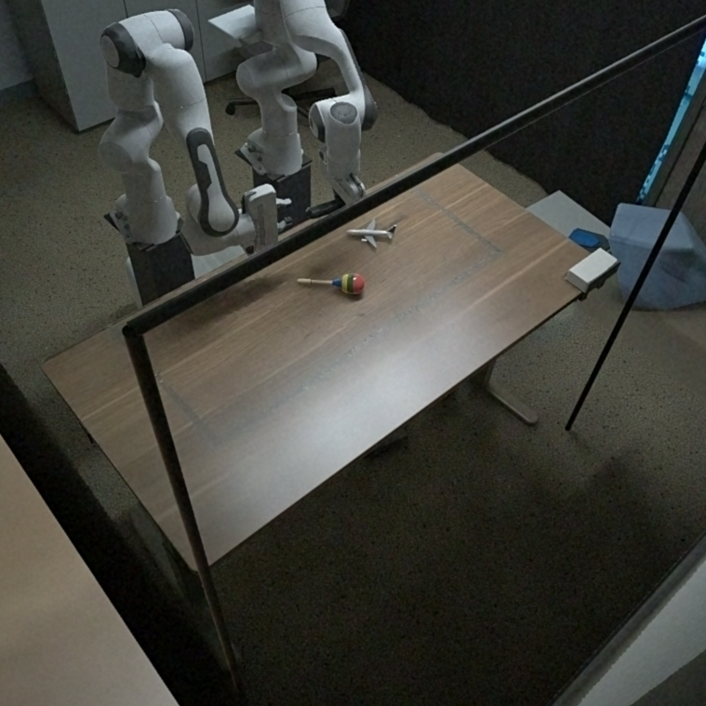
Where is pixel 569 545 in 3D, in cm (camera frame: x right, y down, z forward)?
(75.4, 67.0, 252.1)

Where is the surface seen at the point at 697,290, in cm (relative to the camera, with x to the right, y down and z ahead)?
(151.1, -27.4, 318.0)

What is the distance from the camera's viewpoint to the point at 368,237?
7.175ft

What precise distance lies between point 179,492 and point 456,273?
4.088ft

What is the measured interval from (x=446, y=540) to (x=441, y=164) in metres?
1.757

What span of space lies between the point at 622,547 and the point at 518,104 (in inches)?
85.70

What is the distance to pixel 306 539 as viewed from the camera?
249.4 cm

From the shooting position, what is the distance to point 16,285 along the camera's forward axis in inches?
125.28

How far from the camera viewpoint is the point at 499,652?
2.285 metres

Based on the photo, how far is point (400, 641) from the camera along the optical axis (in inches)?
90.33

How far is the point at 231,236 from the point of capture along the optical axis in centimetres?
186.2

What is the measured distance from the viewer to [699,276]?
310.0 centimetres

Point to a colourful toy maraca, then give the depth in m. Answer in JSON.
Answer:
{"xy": [353, 283], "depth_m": 2.012}

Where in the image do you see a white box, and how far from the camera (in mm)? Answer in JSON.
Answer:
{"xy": [602, 267], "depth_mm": 2102}

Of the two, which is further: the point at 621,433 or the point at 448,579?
the point at 621,433

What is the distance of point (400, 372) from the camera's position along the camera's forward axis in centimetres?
188.6

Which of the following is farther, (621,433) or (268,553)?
(621,433)

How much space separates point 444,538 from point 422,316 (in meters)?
0.909

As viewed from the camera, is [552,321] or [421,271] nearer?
[421,271]
